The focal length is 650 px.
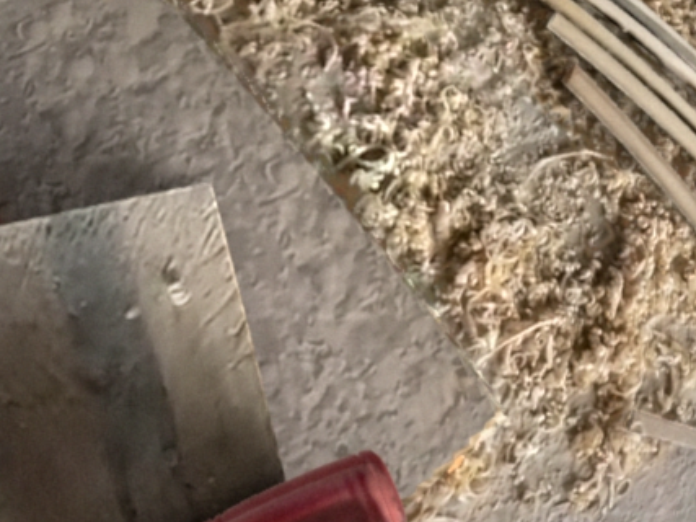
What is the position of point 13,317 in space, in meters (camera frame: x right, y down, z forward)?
(-0.123, 0.022, 0.217)

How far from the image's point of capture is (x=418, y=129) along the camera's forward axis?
29.2cm

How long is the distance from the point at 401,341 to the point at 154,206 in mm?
125

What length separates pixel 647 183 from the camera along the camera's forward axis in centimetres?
32.6

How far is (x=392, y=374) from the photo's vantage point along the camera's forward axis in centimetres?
28.8

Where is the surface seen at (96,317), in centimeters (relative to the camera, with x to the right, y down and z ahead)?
(-9.2, 2.1, 22.5)

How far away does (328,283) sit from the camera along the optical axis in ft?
0.928

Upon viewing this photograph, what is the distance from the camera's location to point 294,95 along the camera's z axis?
284 mm

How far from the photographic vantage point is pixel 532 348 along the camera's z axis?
30.2cm

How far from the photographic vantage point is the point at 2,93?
0.825ft

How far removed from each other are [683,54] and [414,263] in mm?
207

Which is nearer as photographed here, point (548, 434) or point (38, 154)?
point (38, 154)

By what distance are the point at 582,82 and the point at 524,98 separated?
0.033 meters

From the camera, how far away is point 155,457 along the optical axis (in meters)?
0.228

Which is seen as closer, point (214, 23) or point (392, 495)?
point (392, 495)

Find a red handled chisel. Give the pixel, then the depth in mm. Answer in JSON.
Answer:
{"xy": [351, 493], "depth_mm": 221}

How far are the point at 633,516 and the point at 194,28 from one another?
0.335 m
